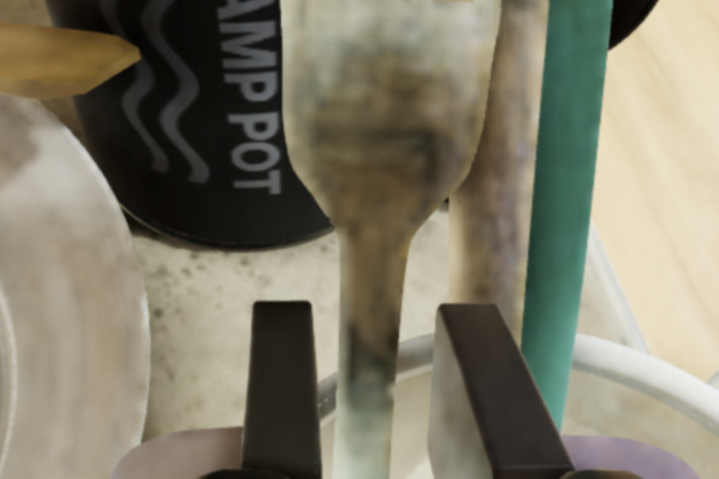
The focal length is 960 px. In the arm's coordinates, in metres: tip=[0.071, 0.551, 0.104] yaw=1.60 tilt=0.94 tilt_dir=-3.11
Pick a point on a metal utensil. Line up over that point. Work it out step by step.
Metal utensil: at (362, 137)
Spot straight below the gripper: (367, 410)
Error right in the image ≈ -0.001 m
Error up in the image ≈ 0.026 m
Image right, in the arm's axes = (cos(yaw), sin(yaw)) = (cos(1.60), sin(1.60)) = (-0.029, 1.000)
Image up, in the arm's axes = (-sin(yaw), cos(yaw)) = (-1.000, -0.029)
Move = error right × image right + error up × image up = -0.001 × (-0.029, 1.000) + 0.026 × (-1.000, -0.029) = (-0.026, -0.002) m
Target = tip + move = (0.071, 0.551) + (-0.026, -0.002) = (0.045, 0.549) m
Distance to move = √((-0.026)² + (-0.002)²) = 0.026 m
Lined up already (within 0.02 m)? 0.026 ≥ 0.02, so no
